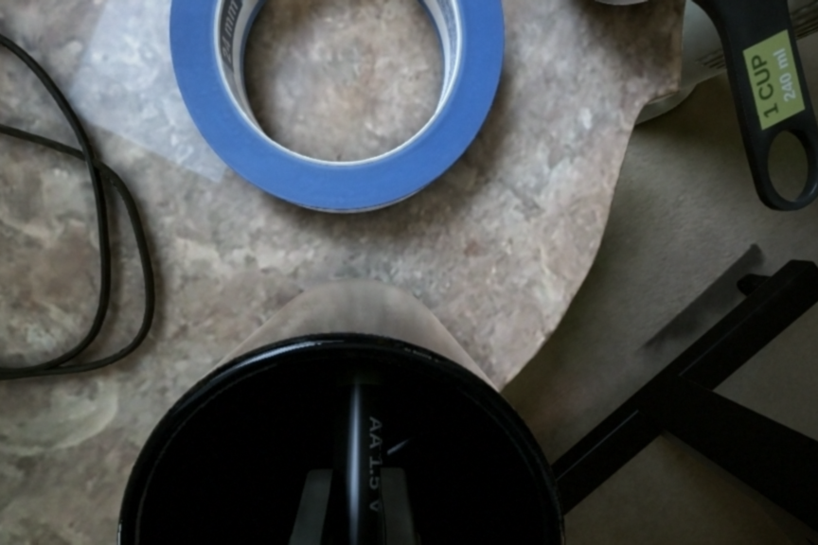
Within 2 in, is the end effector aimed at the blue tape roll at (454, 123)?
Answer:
No.
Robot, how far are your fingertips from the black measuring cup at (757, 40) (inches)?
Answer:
I estimate 7.1 in.
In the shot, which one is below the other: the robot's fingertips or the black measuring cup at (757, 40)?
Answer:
The robot's fingertips appear below the black measuring cup at (757, 40) in the shot.
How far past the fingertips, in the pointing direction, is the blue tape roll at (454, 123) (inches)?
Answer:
Still 1.7 in.
